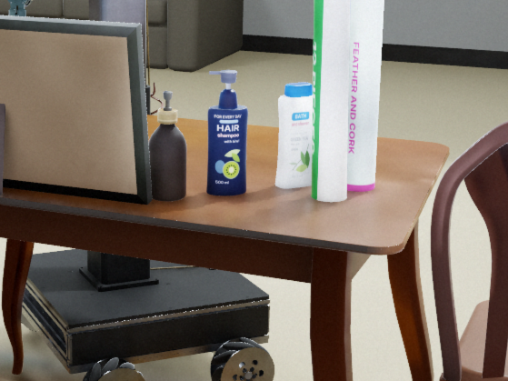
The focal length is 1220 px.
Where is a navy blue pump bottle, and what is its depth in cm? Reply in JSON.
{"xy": [230, 159], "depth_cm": 235.8}
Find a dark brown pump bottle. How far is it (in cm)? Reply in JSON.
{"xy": [172, 162], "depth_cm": 232.3}
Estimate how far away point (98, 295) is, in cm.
323.3
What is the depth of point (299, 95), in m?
2.389
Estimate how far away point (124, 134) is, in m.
2.285
